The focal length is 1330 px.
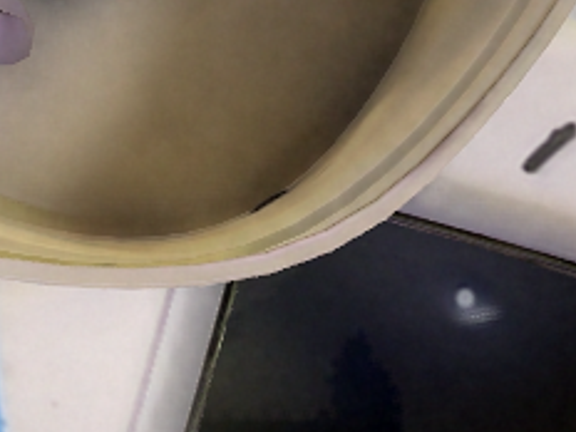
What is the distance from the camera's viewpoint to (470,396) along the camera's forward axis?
0.239 meters

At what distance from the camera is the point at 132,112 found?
0.814ft

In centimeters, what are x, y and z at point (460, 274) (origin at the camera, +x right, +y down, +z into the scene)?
(3.1, 1.0, 24.2)

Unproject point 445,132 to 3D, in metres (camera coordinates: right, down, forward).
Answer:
(0.019, -0.010, 0.167)

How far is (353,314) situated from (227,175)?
3.5cm

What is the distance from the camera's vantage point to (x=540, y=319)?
24.2cm

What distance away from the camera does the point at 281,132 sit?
0.824 feet

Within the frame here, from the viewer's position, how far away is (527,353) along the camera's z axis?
241mm

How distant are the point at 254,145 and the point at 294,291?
0.099 feet

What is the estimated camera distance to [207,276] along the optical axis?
0.523ft

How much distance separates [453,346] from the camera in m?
0.240

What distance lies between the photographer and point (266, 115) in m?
0.251

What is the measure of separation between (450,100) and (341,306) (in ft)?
0.219

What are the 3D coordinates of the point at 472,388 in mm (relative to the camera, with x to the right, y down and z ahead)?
(32, 30, 239)

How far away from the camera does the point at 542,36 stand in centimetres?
16.9
